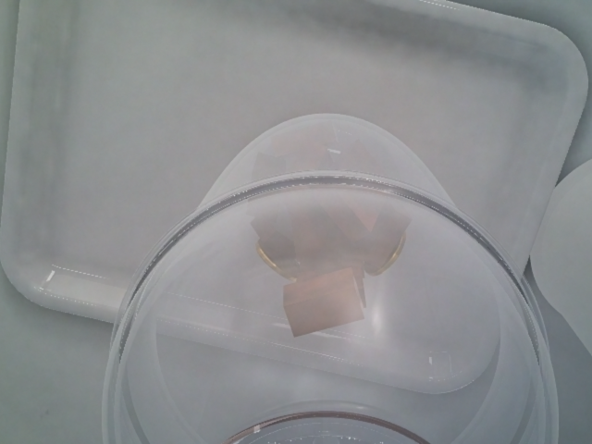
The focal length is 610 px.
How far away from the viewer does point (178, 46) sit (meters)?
In camera coordinates, point (178, 46) has a depth of 0.267 meters.

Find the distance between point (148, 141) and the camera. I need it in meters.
The range from the camera to point (148, 141) is 0.280 meters.

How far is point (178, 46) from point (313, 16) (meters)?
Measured point to point, point (178, 46) and point (313, 16) are 0.060 meters apart.

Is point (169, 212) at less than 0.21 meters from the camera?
no

